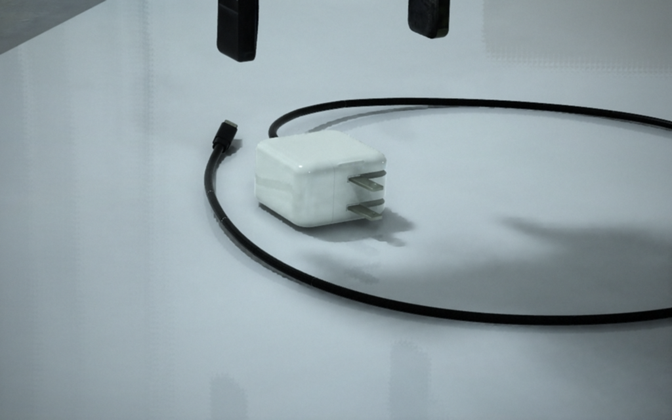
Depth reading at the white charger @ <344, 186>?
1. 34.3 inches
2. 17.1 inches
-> 1.
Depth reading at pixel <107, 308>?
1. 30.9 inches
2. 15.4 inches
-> 1.
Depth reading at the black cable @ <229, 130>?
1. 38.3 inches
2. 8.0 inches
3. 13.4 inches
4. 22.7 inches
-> 1.
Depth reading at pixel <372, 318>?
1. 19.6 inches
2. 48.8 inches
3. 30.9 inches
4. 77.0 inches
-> 3.
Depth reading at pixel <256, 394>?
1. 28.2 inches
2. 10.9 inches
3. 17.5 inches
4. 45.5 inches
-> 1.
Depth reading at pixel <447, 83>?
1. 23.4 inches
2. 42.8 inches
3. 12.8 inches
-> 2.
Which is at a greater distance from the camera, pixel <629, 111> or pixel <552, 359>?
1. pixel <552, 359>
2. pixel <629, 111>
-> 2.
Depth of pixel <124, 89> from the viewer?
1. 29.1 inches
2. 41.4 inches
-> 2.
